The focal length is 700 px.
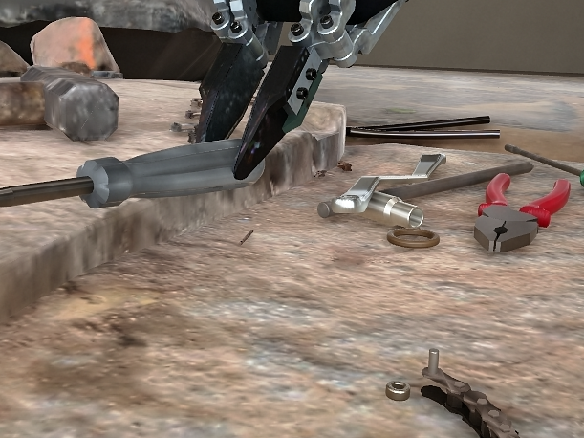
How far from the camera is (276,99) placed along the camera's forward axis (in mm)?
283

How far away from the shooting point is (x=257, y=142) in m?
0.287

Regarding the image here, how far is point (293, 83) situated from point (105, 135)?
26.8 centimetres

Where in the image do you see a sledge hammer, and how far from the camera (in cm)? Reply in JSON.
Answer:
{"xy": [56, 90], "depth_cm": 50.4}

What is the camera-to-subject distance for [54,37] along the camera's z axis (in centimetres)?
92.0

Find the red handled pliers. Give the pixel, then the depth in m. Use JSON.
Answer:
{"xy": [506, 234], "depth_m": 0.431}

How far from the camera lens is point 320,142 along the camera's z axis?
25.17 inches

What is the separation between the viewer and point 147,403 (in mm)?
247

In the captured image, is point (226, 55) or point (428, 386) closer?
point (428, 386)

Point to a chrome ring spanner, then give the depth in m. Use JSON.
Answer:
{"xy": [361, 194], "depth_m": 0.473}

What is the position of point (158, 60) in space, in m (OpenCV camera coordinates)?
(-0.228, -0.269, 1.195)

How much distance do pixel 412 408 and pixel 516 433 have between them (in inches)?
1.60

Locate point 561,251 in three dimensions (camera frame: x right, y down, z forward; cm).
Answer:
(17.0, 2.0, 44.3)

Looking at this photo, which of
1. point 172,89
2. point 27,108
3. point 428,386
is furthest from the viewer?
point 172,89

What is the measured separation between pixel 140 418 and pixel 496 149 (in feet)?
3.398

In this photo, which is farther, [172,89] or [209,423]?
[172,89]

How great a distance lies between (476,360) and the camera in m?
0.288

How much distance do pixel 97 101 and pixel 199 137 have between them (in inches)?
9.34

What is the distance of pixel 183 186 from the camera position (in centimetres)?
26.2

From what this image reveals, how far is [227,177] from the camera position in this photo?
11.10 inches
